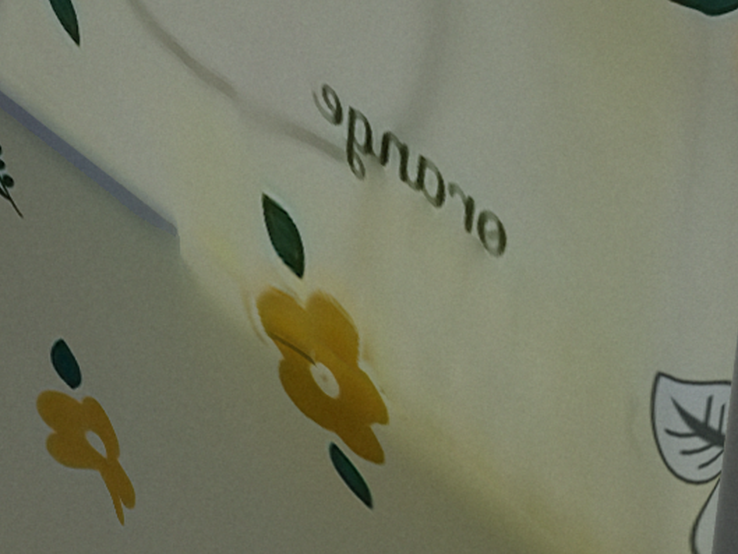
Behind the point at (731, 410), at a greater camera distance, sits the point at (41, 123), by 44.0 centimeters.
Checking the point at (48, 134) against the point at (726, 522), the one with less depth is the point at (726, 522).
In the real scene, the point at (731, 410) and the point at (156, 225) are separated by 45.8 centimeters, point to point.
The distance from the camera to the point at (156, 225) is 126.4 centimeters.
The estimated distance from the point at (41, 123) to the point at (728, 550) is 48.8 centimeters.
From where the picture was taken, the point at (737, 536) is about 88.8 centimeters away.
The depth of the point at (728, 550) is 89.6 centimeters.
